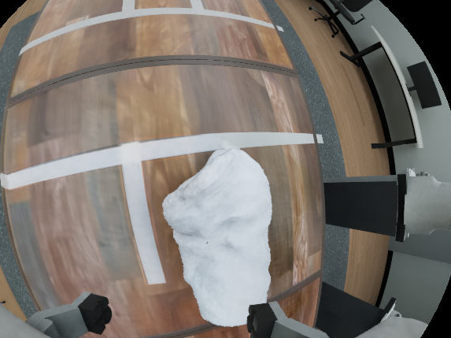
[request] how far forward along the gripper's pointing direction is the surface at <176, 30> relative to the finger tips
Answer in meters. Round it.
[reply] approximately 0.17m
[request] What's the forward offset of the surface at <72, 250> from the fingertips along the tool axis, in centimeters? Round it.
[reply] approximately 12cm
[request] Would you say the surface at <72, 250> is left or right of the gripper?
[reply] left
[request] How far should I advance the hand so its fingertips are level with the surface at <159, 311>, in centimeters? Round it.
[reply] approximately 15cm
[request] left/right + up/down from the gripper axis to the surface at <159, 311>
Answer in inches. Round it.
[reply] left by 2in, down by 5in
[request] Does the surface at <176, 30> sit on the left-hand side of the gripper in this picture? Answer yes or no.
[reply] yes
